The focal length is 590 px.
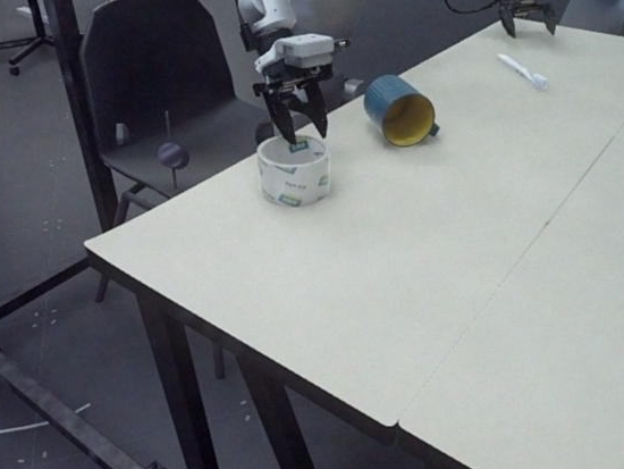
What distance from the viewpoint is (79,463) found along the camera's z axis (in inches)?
52.02

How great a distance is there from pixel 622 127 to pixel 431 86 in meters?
0.32

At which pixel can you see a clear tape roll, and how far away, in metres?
(278, 169), 0.690 metres

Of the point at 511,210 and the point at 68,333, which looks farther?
the point at 68,333

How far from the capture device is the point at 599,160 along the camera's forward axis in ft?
2.66

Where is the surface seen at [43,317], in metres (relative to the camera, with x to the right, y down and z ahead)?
(-0.769, 0.237, 1.712)

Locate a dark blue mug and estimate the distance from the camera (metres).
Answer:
(415, 120), 0.877 metres

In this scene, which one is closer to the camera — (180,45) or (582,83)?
(582,83)

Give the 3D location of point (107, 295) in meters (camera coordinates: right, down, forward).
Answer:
(-0.614, 0.184, 1.786)

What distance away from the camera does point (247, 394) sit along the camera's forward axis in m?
1.47

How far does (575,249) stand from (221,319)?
0.39 meters

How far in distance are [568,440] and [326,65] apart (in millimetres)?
955

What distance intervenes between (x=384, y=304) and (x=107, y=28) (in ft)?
3.99

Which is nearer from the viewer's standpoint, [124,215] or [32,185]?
[124,215]

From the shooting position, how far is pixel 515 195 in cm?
73.4

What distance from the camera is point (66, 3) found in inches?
55.99

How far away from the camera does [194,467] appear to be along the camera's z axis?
2.983ft

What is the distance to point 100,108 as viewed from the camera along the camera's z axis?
145.7 cm

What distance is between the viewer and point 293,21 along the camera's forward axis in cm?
71.8
